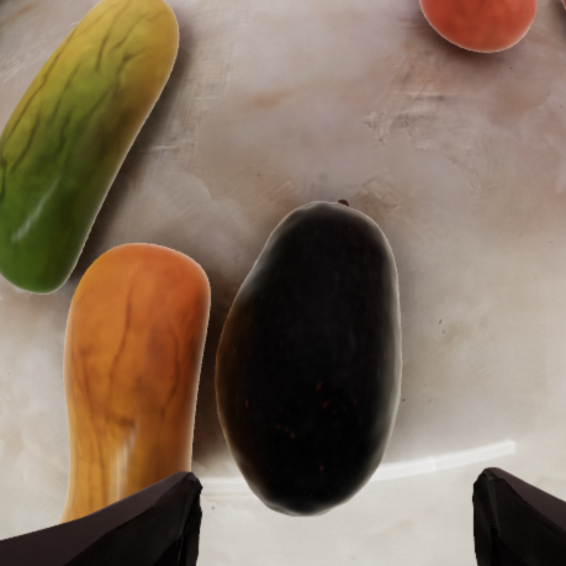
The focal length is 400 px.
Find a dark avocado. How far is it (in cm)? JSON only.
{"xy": [336, 377], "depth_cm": 8.2}
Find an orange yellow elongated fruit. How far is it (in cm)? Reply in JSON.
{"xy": [160, 333], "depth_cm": 9.3}
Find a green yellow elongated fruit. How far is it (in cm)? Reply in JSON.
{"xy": [75, 165], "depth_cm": 10.5}
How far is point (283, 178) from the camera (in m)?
0.138
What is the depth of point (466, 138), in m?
0.143
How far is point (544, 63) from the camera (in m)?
0.152
